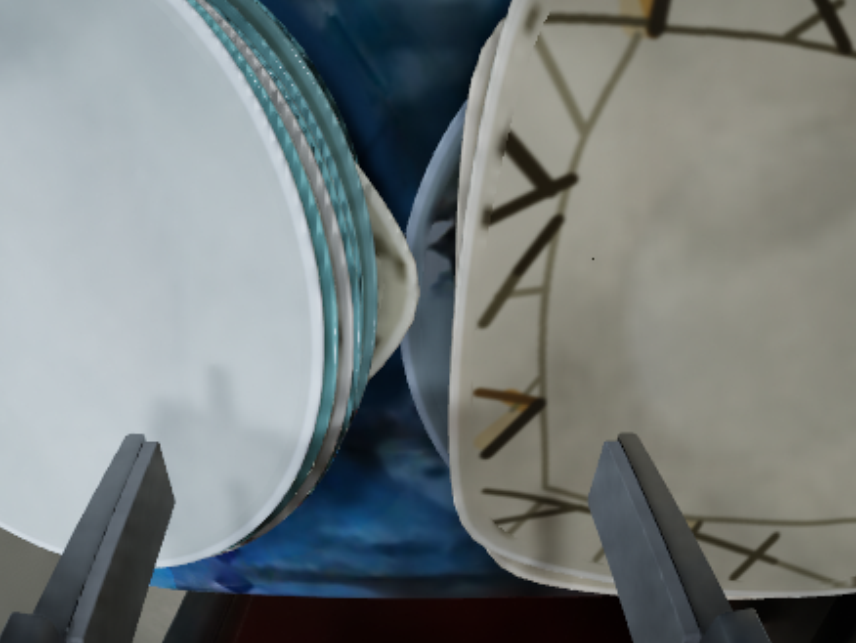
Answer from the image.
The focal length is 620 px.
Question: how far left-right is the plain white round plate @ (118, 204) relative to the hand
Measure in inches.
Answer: Left by 2.7 inches

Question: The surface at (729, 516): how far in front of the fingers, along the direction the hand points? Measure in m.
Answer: 0.049 meters

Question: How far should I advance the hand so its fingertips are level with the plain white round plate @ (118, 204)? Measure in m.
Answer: 0.060 meters

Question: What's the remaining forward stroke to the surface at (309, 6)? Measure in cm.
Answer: 11.5 centimeters

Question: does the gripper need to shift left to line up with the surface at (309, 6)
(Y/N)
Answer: Y

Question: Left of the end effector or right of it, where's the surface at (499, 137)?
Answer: Right

